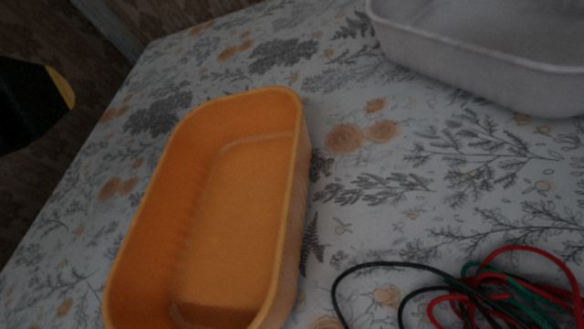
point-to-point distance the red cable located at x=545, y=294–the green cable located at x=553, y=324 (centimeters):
1.5
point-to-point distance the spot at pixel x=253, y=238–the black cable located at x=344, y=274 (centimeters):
11.3
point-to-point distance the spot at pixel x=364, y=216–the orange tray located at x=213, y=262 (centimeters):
15.7
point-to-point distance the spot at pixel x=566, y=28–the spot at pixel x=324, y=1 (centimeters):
33.9
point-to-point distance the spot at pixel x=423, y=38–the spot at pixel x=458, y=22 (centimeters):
11.9
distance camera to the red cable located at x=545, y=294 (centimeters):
16.0
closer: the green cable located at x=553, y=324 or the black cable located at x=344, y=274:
green cable
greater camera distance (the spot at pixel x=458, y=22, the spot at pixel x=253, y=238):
spot at pixel x=458, y=22
